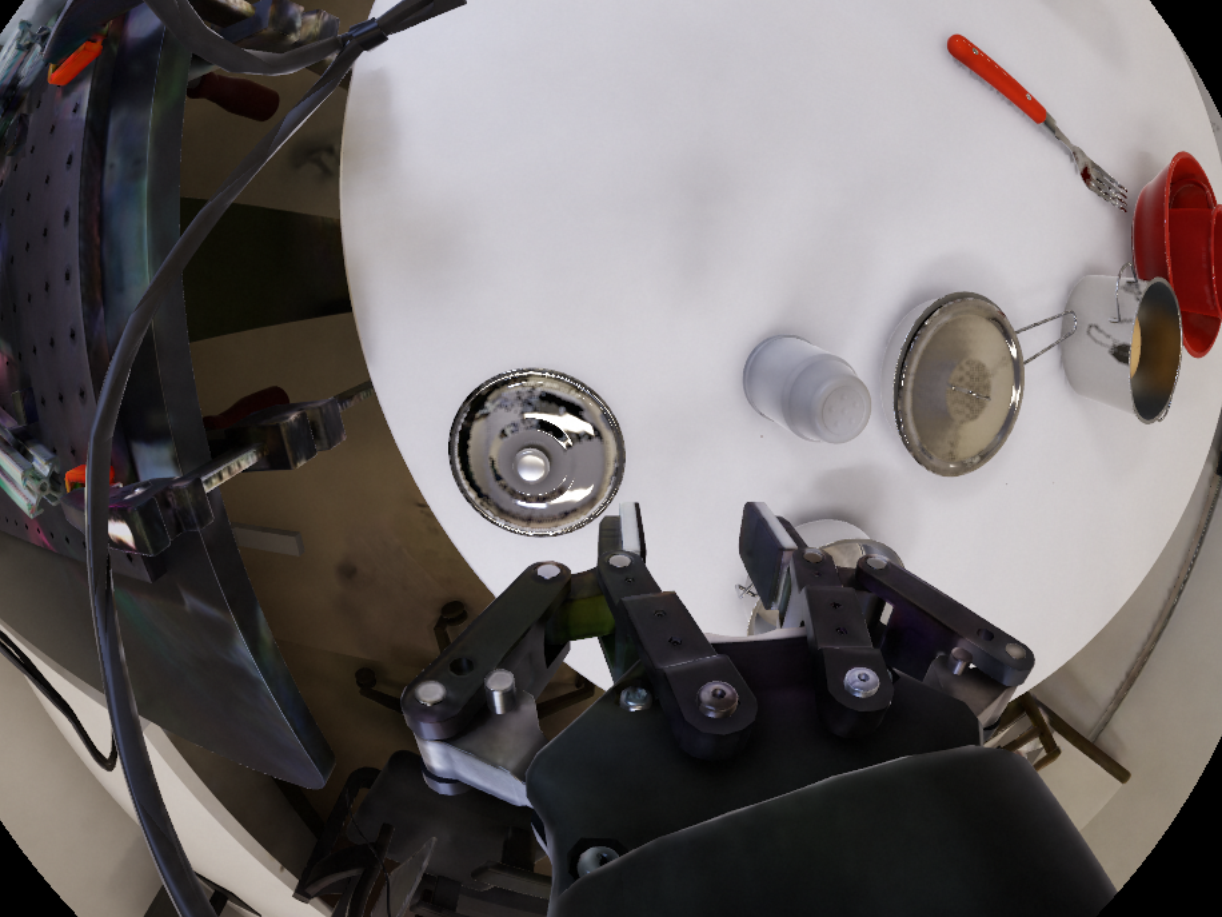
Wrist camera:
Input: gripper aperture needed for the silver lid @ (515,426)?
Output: 9.4 cm
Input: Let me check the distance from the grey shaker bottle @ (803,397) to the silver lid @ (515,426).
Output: 13.7 cm
